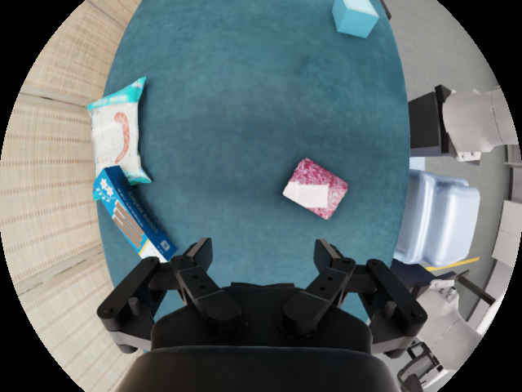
Q: How far laterally do the gripper fingers have to travel to be aligned with the blue cookie box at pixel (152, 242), in centimetres? Count right as positive.
A: -19.2
Q: Straight-line distance, gripper fingertips to the light blue cube, in centimetres?
A: 41.8
Q: Work out whether, in its camera frame, the gripper shifts up or down to point straight at the blue cookie box.
A: down
Q: Which way should the end effector shift to line up with the spot at pixel (103, 222), left or right?
A: left
Q: How far should the end effector advance along its axis to be level with the spot at pixel (223, 16), in centimetres?
A: 15.7
Q: What's the left-right and up-down distance between where the gripper is pointing and the spot at pixel (223, 16), in centimetres? Positive means right and down.
A: -8.5, -40.3
